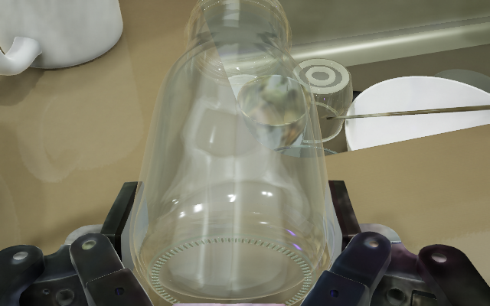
Input: From the wrist camera, does the chopstick show up left or right of the gripper?
Output: Right.
Input: how far till the fingertips are even with the chopstick
Round it.
Output: 25 centimeters.
